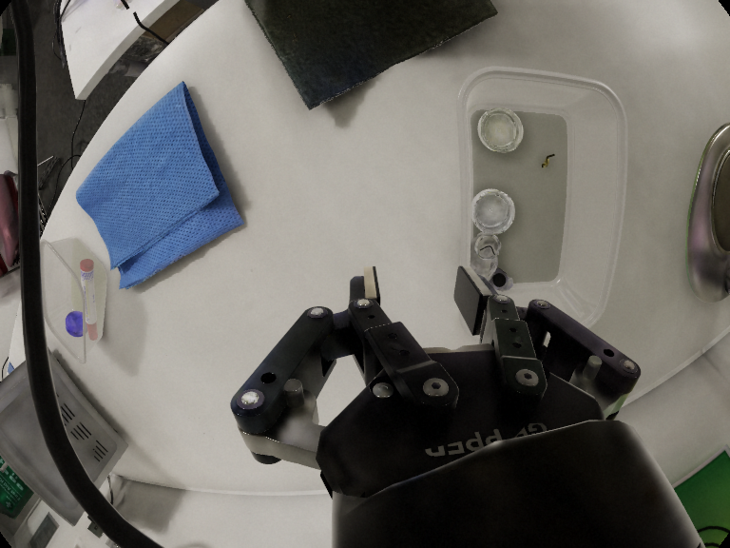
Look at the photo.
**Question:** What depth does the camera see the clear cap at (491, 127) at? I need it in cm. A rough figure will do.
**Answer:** It's roughly 18 cm from the lens.

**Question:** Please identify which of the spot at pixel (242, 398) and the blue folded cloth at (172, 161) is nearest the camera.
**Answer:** The nearer one is the spot at pixel (242, 398).

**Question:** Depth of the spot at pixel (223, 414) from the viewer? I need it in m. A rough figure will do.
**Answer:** The depth is 0.35 m.

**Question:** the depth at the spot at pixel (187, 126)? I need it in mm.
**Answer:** Looks like 194 mm.

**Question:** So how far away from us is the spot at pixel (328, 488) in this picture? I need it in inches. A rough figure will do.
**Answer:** Estimated at 3 in.

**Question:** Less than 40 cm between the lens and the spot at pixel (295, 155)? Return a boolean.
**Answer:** true

